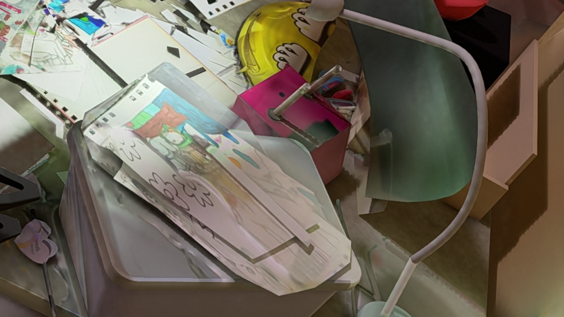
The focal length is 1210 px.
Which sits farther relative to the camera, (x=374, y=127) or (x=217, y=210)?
(x=374, y=127)

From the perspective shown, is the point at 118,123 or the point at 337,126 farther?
the point at 337,126

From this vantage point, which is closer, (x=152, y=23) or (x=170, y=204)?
(x=170, y=204)

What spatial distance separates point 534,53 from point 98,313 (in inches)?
30.57

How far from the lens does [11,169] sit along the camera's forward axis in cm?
116.2

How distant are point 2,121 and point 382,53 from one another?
0.46 meters

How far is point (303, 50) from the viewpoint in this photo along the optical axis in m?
1.49

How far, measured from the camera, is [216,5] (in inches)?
58.09

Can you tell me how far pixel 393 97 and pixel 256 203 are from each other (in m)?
0.33

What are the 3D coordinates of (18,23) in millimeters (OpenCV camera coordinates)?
(-280, -144, 1287)

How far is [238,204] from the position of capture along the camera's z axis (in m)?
1.12

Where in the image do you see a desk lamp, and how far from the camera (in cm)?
(392, 315), 127.5 cm

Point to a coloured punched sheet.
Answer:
(200, 140)

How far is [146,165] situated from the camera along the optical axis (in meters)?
1.09

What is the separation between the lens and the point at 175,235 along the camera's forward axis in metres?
1.06

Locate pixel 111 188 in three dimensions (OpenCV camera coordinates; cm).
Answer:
(-15.0, 2.7, 106.3)

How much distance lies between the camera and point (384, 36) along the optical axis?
1.41 metres

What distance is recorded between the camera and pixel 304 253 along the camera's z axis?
1.12 metres

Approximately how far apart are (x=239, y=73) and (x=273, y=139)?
249 mm
